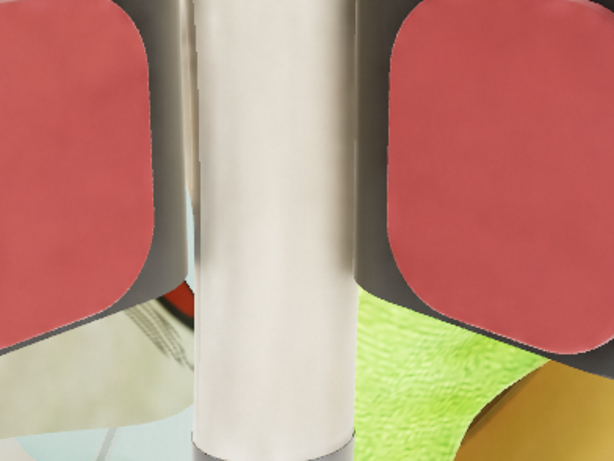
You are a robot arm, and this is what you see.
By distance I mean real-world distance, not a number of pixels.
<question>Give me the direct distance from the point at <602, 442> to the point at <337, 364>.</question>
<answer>12.8 centimeters</answer>
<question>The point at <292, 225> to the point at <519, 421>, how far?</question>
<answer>17.2 centimeters</answer>
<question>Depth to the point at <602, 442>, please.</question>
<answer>26.2 centimeters</answer>
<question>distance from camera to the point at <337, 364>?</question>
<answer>15.0 centimeters</answer>
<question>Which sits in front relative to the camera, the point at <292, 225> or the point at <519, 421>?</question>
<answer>The point at <292, 225></answer>
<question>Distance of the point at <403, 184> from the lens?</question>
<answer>13.1 centimeters</answer>
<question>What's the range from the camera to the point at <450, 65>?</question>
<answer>12.3 centimeters</answer>
